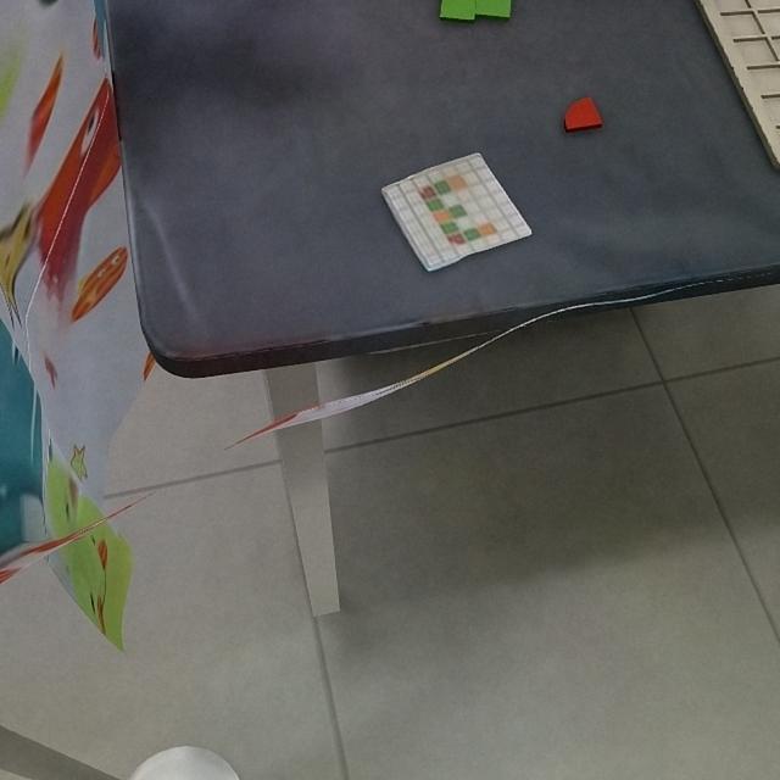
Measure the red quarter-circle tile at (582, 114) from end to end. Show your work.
Physical span ≈ 2.3 cm
Opposite edges: (565, 117), (597, 112)
Span in the image = √((597 - 565)² + (117 - 112)²) = 32 px
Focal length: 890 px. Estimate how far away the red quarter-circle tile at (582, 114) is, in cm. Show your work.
Distance = focal length × physical span / span in the image = 890 × 2.3 / 32 = 64.0 cm
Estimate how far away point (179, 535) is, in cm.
124.5
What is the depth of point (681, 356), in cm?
140.8
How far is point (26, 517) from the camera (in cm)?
51.6
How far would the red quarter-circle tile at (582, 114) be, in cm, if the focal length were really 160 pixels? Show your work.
Distance = focal length × physical span / span in the image = 160 × 2.3 / 32 = 11.5 cm
